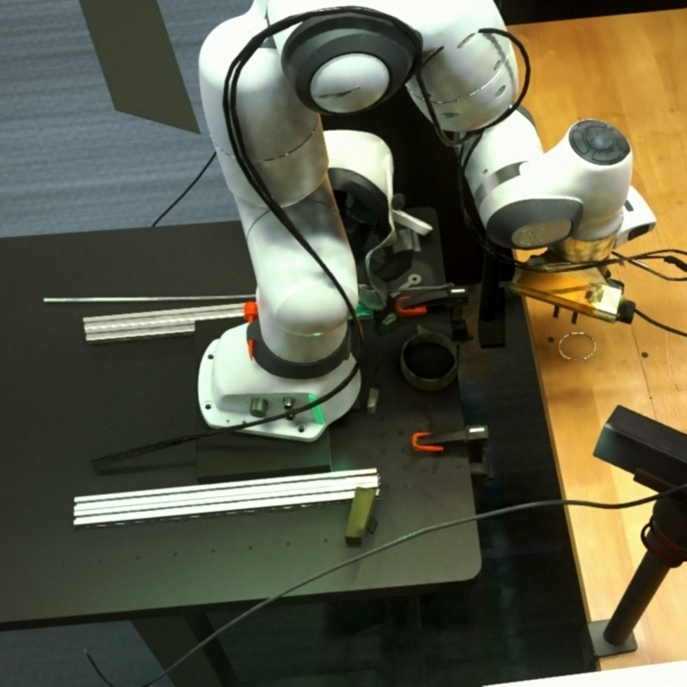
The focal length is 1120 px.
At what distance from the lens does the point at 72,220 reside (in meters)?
2.87

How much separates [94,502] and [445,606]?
100.1cm

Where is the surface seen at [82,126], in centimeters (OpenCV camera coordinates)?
(-70.6, -58.8, 303.6)

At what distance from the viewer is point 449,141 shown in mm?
1082

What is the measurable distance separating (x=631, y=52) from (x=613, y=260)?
0.73 m

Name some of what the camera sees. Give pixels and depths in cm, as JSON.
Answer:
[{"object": "tape roll", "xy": [420, 339], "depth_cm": 162.5}]

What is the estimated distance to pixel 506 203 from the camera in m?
1.25

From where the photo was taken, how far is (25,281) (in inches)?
68.18

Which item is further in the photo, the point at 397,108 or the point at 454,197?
the point at 454,197

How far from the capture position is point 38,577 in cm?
147.8

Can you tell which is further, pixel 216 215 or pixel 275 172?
pixel 216 215

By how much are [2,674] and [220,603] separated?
1.03m

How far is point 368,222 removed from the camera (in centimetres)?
166.6

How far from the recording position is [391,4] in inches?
37.73

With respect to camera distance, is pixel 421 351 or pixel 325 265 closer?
pixel 325 265

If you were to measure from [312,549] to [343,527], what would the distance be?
0.05 meters

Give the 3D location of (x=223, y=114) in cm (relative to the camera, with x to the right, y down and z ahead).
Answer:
(-11.2, -21.3, 103.9)

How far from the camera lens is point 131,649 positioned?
7.469 feet
